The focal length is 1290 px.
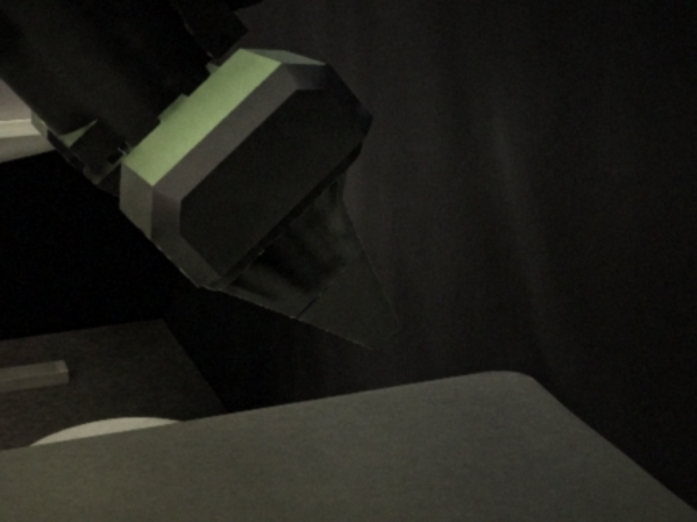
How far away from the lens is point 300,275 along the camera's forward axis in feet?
1.202

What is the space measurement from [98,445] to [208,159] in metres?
0.520

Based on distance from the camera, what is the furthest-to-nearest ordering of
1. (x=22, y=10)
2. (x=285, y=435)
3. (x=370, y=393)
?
(x=370, y=393), (x=285, y=435), (x=22, y=10)

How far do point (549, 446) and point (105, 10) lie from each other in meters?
0.511

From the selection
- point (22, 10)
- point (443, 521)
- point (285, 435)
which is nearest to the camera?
point (22, 10)

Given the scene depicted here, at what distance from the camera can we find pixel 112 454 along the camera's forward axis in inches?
30.92

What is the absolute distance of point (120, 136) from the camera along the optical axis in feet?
1.213

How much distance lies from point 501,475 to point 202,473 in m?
0.176

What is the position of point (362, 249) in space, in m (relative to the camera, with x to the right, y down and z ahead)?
(0.004, -0.003, 0.372)

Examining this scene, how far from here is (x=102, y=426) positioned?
1.731 meters

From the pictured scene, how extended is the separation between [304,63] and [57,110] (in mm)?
87

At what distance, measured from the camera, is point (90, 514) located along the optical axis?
0.717m

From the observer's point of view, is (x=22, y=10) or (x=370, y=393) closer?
(x=22, y=10)

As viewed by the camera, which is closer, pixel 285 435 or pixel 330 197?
pixel 330 197

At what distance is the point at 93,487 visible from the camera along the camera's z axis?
746 millimetres

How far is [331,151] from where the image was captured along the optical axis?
1.052ft

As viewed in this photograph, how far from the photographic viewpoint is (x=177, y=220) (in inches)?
12.21

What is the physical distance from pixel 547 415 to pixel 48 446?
12.44 inches

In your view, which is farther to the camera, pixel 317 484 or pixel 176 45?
pixel 317 484

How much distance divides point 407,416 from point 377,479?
0.285 ft

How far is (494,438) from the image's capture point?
80.4 centimetres

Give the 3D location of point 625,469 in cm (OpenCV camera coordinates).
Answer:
(16.3, 12.3, 76.4)

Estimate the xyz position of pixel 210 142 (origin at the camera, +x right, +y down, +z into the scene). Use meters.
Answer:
(-0.033, -0.029, 0.312)
